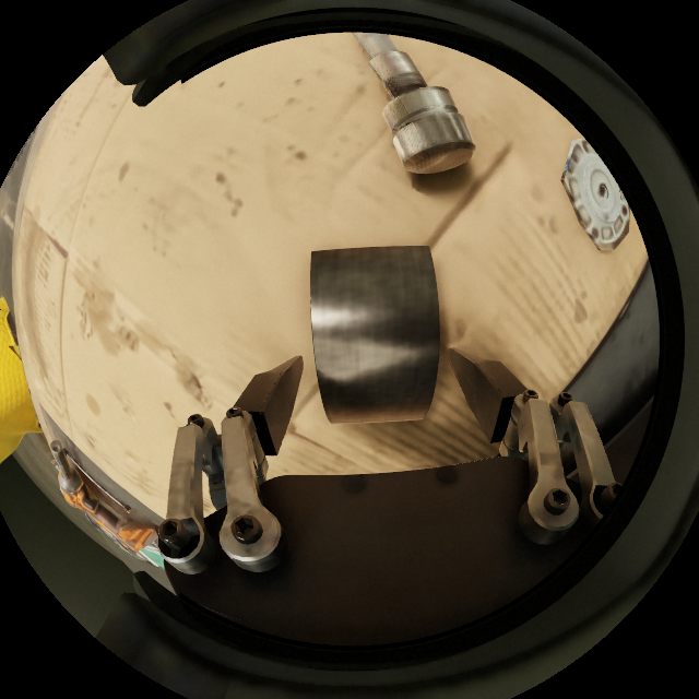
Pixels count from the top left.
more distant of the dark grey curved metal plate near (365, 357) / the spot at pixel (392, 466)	The spot at pixel (392, 466)
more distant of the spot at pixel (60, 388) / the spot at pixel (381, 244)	The spot at pixel (60, 388)
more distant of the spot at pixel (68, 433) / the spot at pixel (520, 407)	The spot at pixel (68, 433)
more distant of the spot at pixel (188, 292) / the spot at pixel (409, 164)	The spot at pixel (188, 292)
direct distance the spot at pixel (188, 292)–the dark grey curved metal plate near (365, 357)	119mm
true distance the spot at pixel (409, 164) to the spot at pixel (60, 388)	434mm
